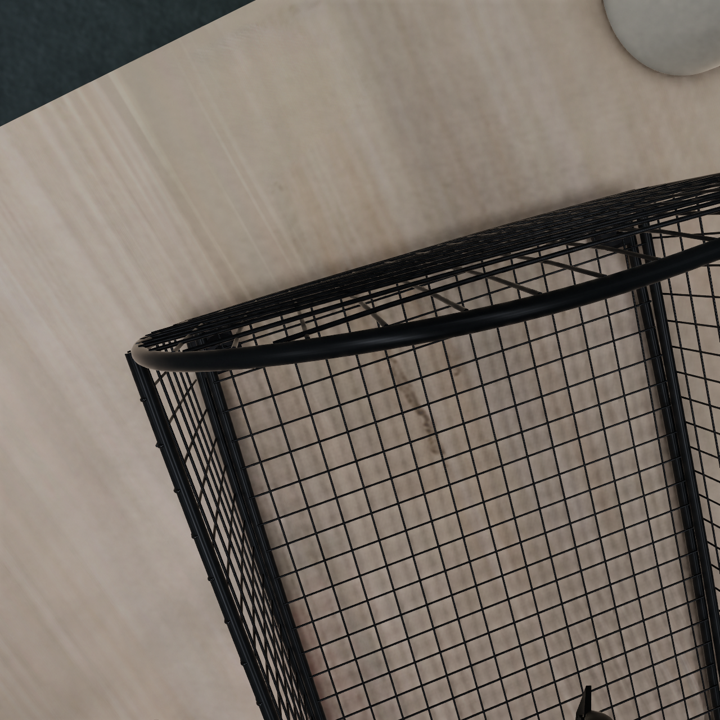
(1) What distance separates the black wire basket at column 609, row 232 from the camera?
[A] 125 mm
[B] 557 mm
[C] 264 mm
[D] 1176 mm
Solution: A
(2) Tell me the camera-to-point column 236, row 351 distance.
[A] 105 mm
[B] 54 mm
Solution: A
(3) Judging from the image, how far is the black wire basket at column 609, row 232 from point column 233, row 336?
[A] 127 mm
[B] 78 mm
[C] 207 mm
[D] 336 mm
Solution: B
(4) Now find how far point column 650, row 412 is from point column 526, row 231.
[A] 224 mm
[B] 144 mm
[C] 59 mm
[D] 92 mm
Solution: B
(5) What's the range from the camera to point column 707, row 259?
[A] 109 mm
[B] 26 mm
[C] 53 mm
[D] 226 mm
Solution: A
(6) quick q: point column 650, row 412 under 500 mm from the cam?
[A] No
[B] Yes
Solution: B
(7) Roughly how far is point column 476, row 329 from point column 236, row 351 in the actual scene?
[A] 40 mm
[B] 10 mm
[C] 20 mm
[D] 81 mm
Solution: A
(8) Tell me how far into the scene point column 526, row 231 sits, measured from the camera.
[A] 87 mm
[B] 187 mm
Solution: B
